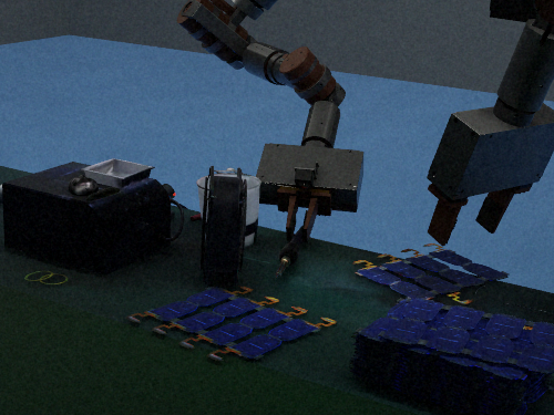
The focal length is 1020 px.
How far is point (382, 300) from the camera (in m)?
1.204
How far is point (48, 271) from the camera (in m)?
1.242
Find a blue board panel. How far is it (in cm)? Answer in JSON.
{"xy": [161, 313], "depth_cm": 113.4}
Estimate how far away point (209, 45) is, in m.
1.782
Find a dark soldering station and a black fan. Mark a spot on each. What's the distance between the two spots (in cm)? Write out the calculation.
Dark soldering station: at (37, 224), depth ~ 128.7 cm
Black fan: at (226, 192), depth ~ 121.4 cm
Difference across the image ~ 24.6 cm
Depth difference = 128.7 - 121.4 = 7.3 cm
Straight-line distance = sqrt(difference across the image**2 + depth difference**2) = sqrt(24.6**2 + 7.3**2) = 25.7 cm
